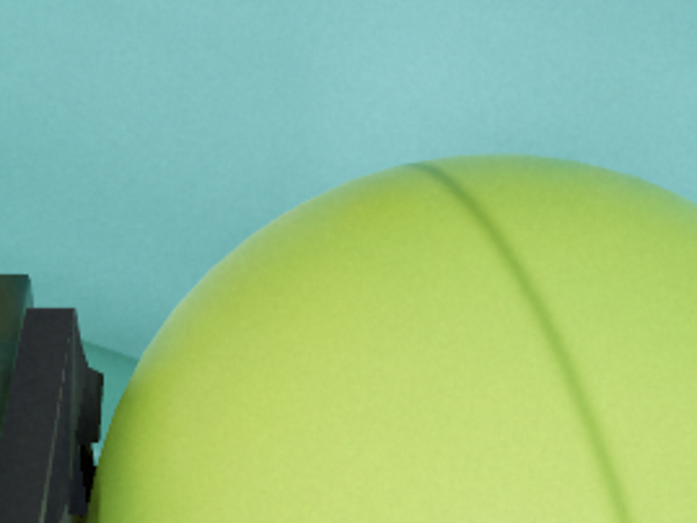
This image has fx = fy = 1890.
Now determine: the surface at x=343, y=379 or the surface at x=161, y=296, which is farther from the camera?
surface at x=161, y=296

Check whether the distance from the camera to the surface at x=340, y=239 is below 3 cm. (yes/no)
No

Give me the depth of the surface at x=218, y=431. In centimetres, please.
6.8

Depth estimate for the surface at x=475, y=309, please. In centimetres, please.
6.6

